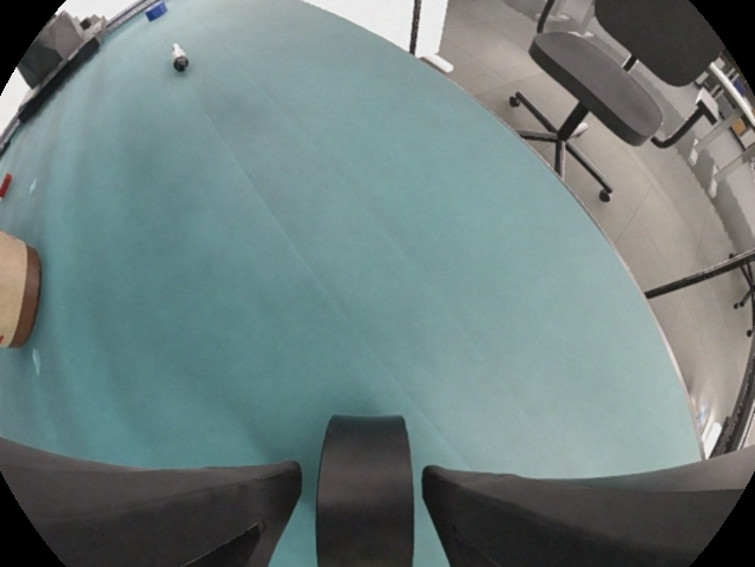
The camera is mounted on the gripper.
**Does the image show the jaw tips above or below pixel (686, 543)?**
above

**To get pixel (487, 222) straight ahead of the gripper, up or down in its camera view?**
up

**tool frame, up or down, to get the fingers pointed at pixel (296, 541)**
down

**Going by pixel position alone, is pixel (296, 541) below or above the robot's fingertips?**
below

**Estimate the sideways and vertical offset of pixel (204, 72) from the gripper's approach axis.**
4.5 inches to the left; 7.9 inches up

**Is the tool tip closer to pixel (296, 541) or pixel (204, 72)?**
pixel (296, 541)

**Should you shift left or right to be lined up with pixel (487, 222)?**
right

